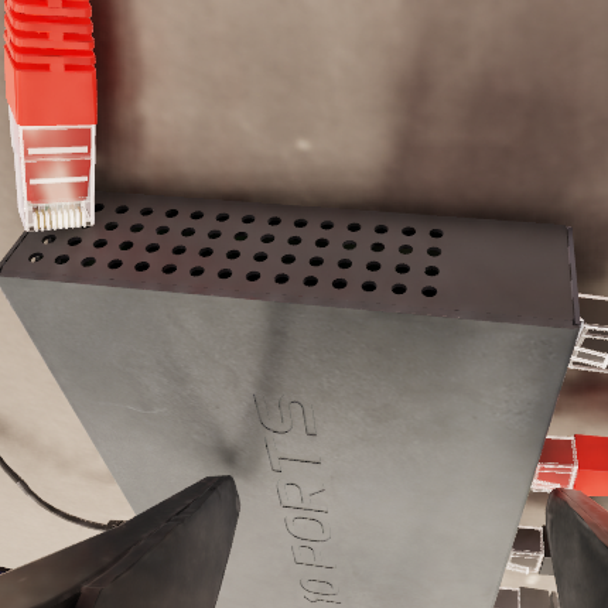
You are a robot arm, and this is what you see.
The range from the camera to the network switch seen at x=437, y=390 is 11.8 centimeters.
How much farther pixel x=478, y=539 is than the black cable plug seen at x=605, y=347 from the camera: 4.4 centimeters.
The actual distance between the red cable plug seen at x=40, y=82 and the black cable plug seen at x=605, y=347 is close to 10.1 centimeters.
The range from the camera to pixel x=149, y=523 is 11.3 centimeters.
